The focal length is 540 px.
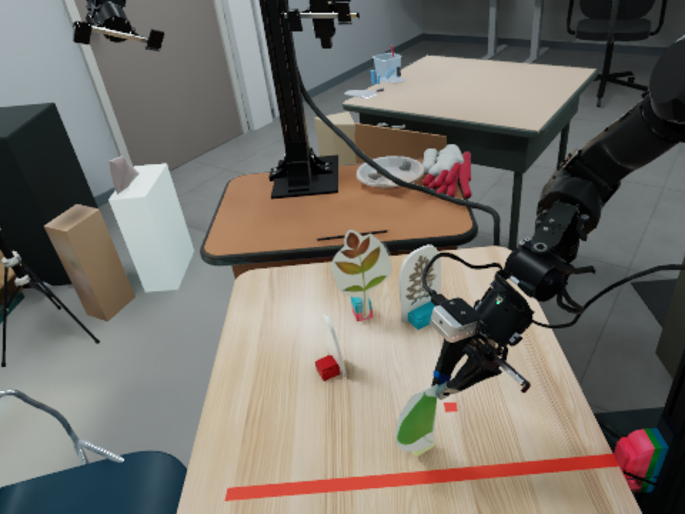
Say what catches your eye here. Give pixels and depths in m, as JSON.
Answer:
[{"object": "autumn leaf branch card", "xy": [363, 276], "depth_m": 0.963}, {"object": "broad green leaf card", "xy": [423, 410], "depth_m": 0.695}]

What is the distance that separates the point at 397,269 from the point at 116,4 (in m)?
0.79

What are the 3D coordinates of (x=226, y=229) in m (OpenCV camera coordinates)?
(-0.284, -0.068, 1.346)

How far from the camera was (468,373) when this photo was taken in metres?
0.65

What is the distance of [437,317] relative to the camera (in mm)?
613

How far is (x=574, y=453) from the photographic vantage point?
74.3cm

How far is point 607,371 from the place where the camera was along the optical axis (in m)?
1.80

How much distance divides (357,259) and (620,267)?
5.735 ft

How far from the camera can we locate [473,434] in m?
0.79

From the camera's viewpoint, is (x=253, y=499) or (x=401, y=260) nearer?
(x=253, y=499)

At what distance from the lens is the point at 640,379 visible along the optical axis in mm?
1761

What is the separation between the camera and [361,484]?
74.4 cm

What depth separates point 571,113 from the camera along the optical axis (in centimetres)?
194.4

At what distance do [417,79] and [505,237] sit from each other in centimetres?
91.1

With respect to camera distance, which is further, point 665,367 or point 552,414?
point 665,367

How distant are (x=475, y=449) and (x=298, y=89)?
1003mm

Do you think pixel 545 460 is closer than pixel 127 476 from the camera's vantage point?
Yes

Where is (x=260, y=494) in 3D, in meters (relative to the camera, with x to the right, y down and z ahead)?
(-0.112, 0.326, 0.750)
